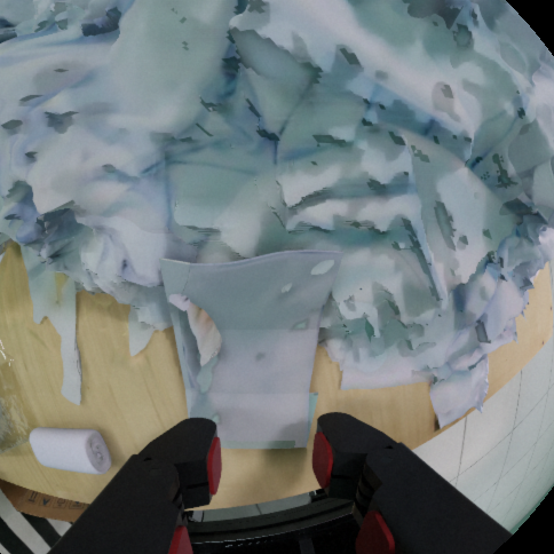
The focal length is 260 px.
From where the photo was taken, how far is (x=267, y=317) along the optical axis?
6.32 inches

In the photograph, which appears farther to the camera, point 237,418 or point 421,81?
point 237,418

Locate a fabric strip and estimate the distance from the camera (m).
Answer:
(272,394), 0.183 m

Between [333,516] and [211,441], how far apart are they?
1.076ft

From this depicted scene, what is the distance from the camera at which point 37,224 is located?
0.317 feet

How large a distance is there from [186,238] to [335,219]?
0.274 feet

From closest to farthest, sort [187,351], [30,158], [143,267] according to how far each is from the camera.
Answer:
[30,158]
[143,267]
[187,351]

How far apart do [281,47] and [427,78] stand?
7.3cm

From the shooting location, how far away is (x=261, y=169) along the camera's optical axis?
13.0 cm

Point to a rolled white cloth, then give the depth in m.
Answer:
[73, 445], 0.136 m

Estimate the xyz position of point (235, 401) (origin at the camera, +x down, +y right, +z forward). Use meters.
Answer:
(0.095, -0.030, 0.180)

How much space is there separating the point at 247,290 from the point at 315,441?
10.6cm

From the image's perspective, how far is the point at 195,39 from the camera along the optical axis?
8.5 centimetres

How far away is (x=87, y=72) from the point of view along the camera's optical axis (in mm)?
81

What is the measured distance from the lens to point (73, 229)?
124 millimetres

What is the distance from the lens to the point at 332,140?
0.105m

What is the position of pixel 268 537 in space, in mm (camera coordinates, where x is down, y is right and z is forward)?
(390, 4, 246)

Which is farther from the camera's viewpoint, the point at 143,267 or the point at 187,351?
the point at 187,351

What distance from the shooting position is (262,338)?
6.57 inches
